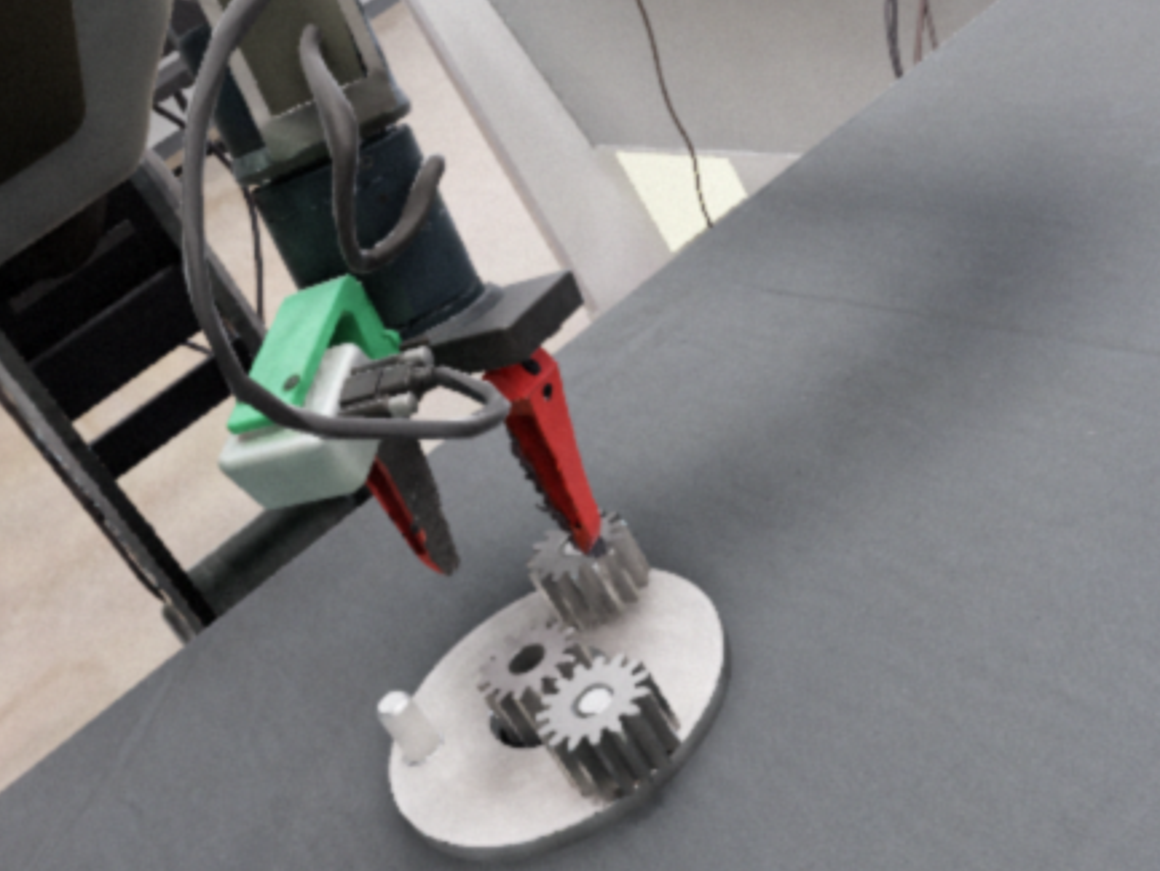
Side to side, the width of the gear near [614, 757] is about 4.2 centimeters.
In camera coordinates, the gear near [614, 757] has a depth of 45.3 centimeters.
